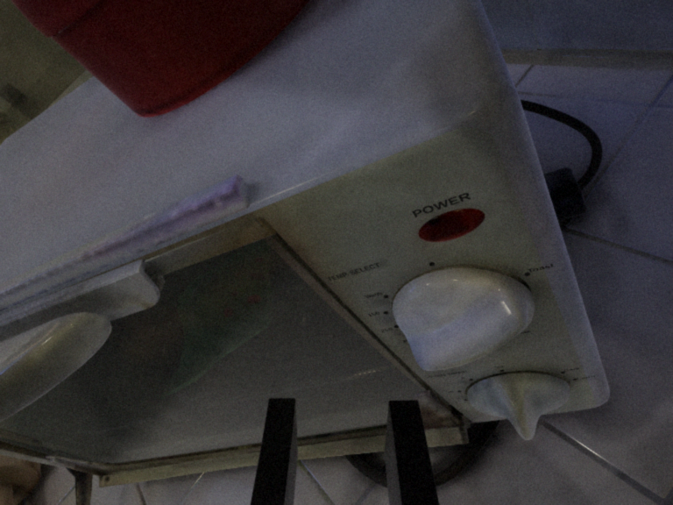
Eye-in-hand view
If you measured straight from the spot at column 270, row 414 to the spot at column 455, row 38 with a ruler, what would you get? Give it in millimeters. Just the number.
99
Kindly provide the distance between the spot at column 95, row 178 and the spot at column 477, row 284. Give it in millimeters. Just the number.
159
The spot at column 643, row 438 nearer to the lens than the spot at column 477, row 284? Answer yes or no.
No.
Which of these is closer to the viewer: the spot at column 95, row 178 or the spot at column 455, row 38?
spot at column 455, row 38
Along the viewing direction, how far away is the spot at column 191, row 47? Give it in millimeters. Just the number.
162
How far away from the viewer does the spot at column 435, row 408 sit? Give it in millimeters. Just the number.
207
